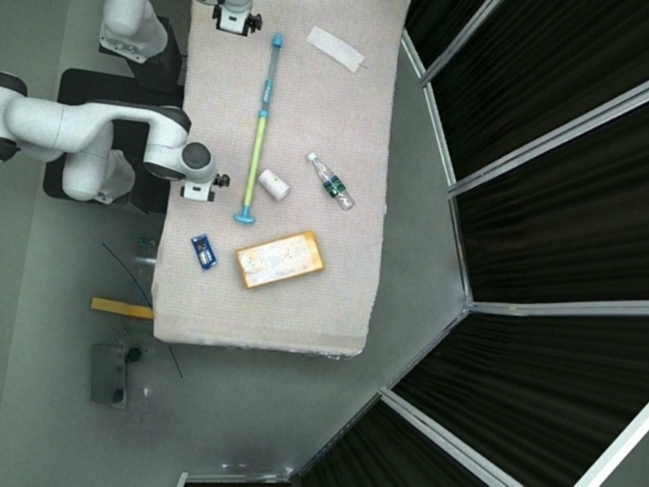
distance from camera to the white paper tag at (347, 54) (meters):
2.3
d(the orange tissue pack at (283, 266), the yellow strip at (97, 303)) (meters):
1.1
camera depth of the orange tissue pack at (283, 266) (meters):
2.2
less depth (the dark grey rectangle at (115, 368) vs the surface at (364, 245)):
surface at (364, 245)
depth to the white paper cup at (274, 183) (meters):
2.2
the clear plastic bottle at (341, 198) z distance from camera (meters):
2.2
